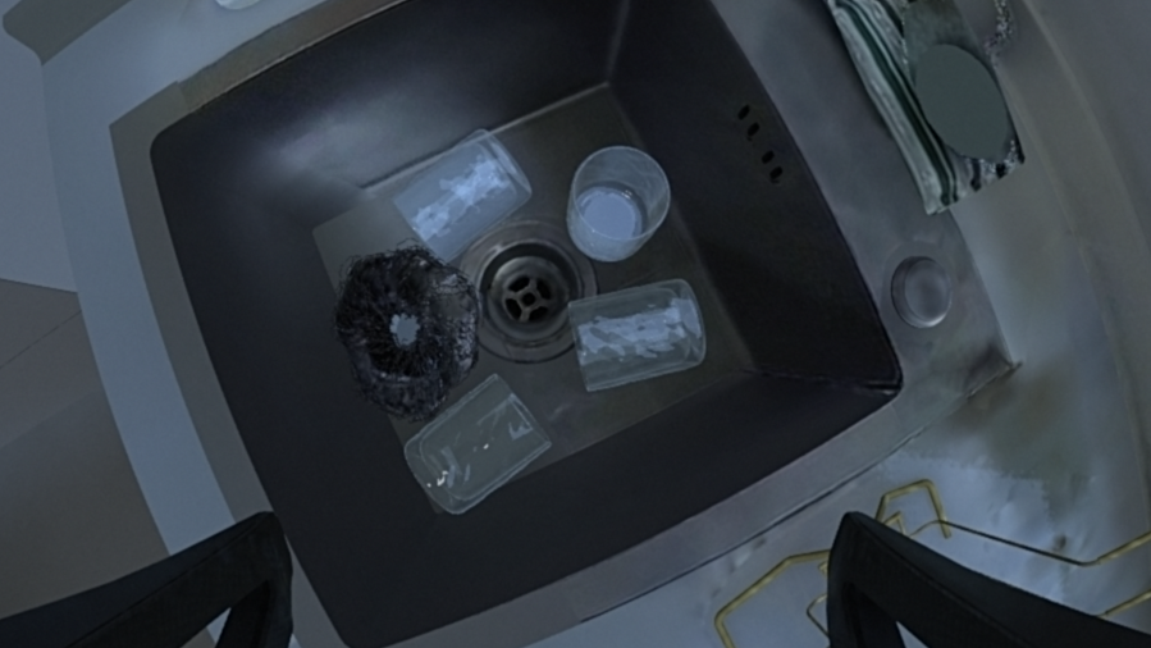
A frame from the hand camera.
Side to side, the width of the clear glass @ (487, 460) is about 2.7 in.
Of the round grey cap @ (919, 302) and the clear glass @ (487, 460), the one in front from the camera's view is the round grey cap.
